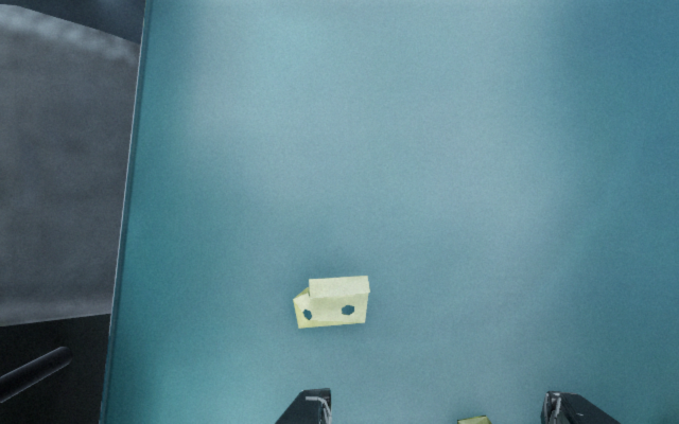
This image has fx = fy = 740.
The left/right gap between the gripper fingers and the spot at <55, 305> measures 10 centimetres left.
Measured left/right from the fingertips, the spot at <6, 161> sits 10 centimetres left.
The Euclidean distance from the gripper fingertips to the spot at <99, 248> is 15 centimetres.
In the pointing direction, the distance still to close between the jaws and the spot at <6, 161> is 10 centimetres.
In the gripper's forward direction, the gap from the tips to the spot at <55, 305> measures 10 centimetres.
